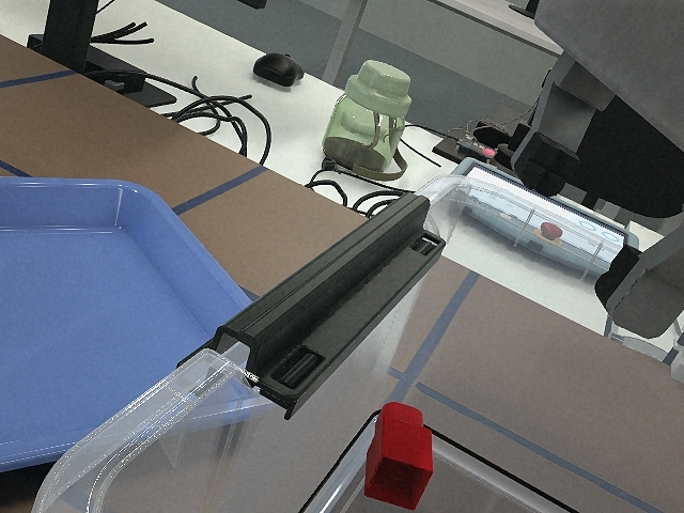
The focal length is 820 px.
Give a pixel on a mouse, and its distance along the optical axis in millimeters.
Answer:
(266, 66), 1370 millimeters

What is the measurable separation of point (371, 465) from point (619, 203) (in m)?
1.764

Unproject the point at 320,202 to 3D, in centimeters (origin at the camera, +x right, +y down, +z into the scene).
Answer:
(-2.2, -5.4, 82.1)

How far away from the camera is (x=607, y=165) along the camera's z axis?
6.776 ft

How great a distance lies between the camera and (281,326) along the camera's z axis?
0.263 meters

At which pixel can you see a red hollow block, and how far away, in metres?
(406, 435), 0.480 metres

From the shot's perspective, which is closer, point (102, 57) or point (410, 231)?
point (410, 231)

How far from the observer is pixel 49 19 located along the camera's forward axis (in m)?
1.002

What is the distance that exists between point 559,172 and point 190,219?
1.464 ft

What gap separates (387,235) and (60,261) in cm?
30.5

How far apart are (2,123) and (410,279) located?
51.2 centimetres

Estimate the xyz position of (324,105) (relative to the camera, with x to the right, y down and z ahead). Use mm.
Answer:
(-30, -256, 1391)

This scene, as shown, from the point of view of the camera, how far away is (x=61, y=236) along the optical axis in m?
0.597

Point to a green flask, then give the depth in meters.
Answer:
(376, 121), 1.116 meters

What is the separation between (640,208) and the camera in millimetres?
2069

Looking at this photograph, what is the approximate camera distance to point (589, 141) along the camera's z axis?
2063mm

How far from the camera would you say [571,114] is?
0.993ft

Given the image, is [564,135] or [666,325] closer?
[666,325]

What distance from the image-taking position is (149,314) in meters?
0.551

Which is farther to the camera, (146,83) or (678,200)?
(678,200)
